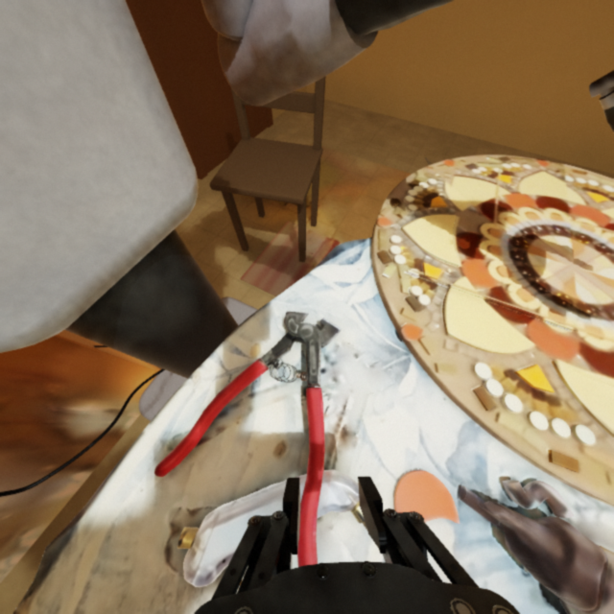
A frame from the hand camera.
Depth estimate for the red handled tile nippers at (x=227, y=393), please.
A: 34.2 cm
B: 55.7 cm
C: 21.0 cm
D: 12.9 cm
C
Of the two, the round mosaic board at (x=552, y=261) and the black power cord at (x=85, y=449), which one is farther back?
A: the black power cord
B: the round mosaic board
A
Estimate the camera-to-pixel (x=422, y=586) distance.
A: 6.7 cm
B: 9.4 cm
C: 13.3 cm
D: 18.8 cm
A
